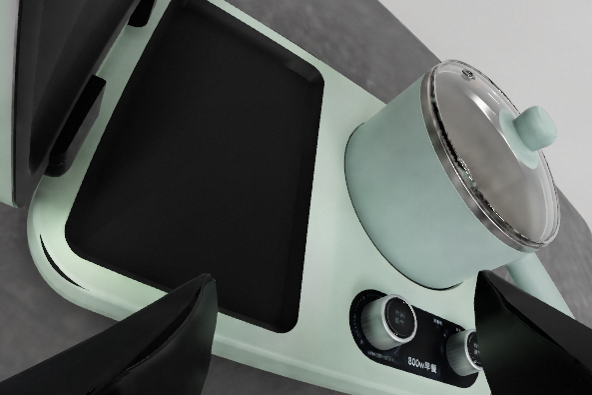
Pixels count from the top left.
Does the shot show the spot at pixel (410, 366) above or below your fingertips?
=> The spot at pixel (410, 366) appears below the fingertips in the shot.
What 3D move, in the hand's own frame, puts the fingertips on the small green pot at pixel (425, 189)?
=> The hand-frame displacement from the fingertips to the small green pot at pixel (425, 189) is 5.5 cm right, 5.2 cm down and 21.1 cm forward.
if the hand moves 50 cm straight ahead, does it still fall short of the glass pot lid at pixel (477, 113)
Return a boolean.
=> False
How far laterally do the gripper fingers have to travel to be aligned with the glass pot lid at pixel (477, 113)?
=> 9.3 cm right to line up with the glass pot lid at pixel (477, 113).
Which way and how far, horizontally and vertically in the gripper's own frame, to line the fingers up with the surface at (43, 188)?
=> Aligning the claw with the surface at (43, 188) in the tool frame takes 14.6 cm left and 1.5 cm down.
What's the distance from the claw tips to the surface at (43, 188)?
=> About 18.7 cm.
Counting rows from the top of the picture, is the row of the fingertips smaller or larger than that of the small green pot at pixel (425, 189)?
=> The row number is larger for the fingertips.
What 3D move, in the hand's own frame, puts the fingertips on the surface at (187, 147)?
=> Measured from the fingertips in the end effector's frame, the surface at (187, 147) lies 9.5 cm left, 2.1 cm down and 20.3 cm forward.
